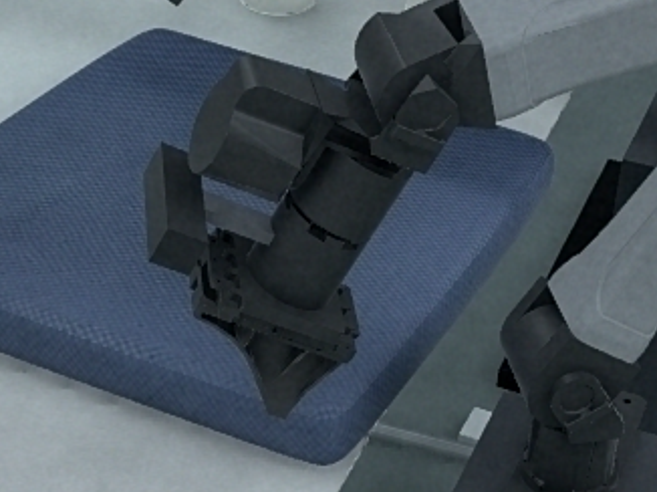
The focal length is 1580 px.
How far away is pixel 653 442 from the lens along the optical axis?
1.142 metres

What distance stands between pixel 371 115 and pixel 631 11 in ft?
0.513

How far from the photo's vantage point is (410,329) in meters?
1.137

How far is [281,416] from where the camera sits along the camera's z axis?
102.6 cm

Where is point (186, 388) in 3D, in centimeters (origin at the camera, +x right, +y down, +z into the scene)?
(-9.8, 9.8, 109.3)

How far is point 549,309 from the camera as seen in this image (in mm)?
1039

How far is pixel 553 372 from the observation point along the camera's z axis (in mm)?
1004

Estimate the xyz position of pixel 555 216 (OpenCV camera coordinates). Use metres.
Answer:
(0.379, -0.049, 2.632)

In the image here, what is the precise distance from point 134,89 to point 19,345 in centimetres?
32.2

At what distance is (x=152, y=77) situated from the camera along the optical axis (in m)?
1.408

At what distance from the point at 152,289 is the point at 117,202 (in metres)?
0.116

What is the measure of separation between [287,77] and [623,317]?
274mm

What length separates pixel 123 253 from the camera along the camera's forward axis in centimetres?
119.5

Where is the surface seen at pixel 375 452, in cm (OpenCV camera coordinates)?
(6.5, 28.3, 215.6)

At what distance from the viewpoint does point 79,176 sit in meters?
1.277

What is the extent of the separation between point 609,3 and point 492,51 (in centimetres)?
7.2

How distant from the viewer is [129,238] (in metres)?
1.210

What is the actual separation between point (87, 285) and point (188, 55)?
13.73 inches
